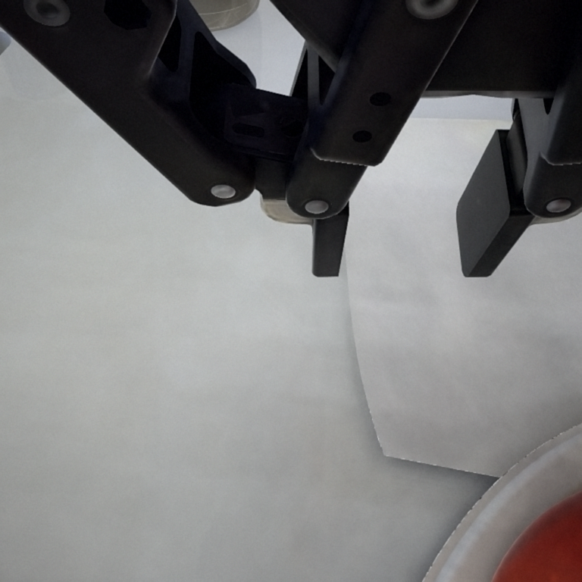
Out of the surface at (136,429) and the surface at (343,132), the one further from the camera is the surface at (136,429).
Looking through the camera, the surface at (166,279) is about 9 in away.
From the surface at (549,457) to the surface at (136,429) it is 4 in.
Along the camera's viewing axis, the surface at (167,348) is 8 in out.
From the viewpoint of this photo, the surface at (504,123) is 11 in away.
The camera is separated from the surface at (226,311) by 8 in.
